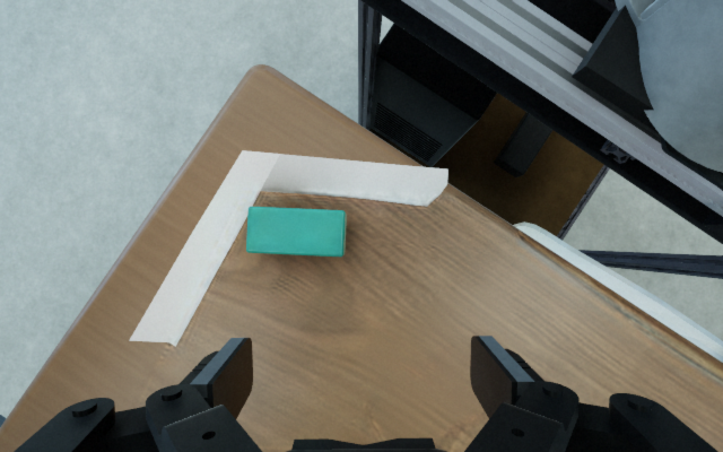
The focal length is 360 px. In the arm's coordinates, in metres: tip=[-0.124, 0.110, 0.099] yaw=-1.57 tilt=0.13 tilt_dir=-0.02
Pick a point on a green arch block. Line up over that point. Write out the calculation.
Green arch block: pixel (298, 225)
Spot straight below the gripper: (360, 307)
Gap right in the picture: about -0.037 m
Gap up in the picture: about 0.056 m
Picture right, in the arm's axes = (cos(yaw), sin(yaw)) = (cos(-1.57), sin(-1.57)) = (0.001, -1.000)
Picture up, in the arm's axes = (-sin(yaw), cos(yaw)) = (1.000, 0.001)
Move = gap right * picture right + gap up * picture up = -0.037 * (0.001, -1.000) + 0.056 * (1.000, 0.001) = (0.056, 0.037) m
New position = tip + move = (-0.124, 0.110) + (0.056, 0.037) = (-0.068, 0.147) m
Distance to move = sqrt(0.056^2 + 0.037^2) = 0.067 m
Lined up before the move (within 0.02 m)? 0.067 >= 0.02, so no
